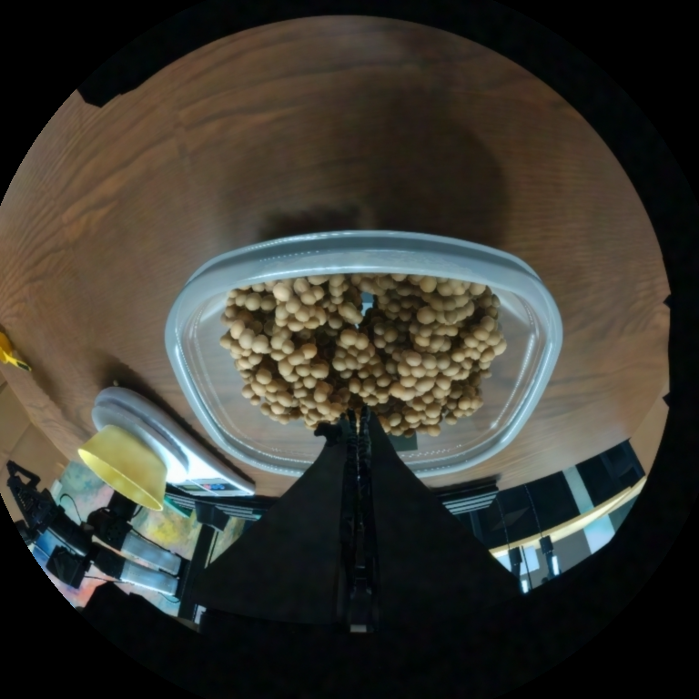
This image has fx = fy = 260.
Query: the move, not forward, that aims the claw at the white kitchen scale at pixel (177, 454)? Use inches. Roughly is fine.
Result: 7 left and 5 down
Query: Are my finger tips less than 0.8 inches off from pixel (402, 418)? Return a boolean.
Result: False
Query: How far must I push the gripper forward so the fingertips line up with pixel (622, 396)? Use inches. Roughly is fine.
Result: 3
